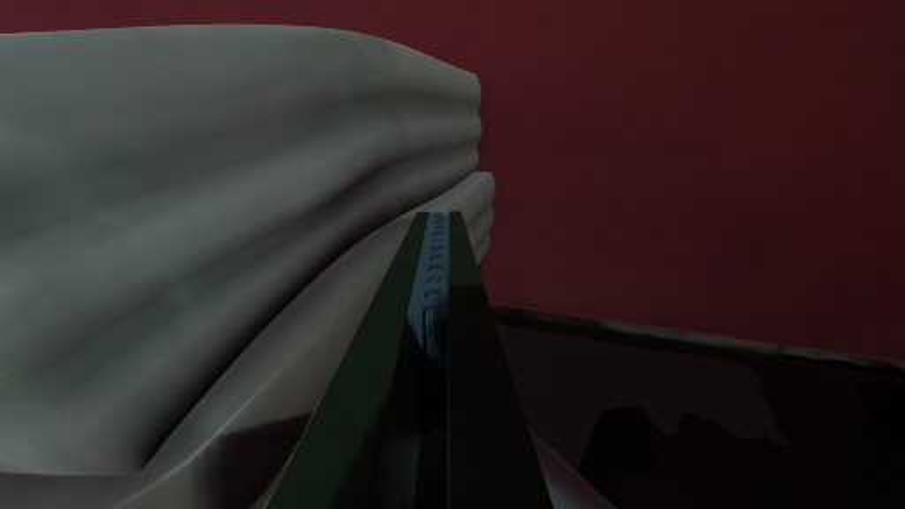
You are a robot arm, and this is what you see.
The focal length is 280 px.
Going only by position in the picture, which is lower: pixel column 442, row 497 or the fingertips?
pixel column 442, row 497
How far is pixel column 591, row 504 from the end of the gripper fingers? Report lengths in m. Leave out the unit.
0.209
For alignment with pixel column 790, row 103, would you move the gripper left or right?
right
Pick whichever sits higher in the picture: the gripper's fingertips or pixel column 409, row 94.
pixel column 409, row 94
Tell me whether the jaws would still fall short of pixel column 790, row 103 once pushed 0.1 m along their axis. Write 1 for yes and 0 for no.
1
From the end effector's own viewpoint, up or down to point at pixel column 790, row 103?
up
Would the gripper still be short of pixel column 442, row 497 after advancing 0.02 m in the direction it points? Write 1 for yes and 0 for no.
1
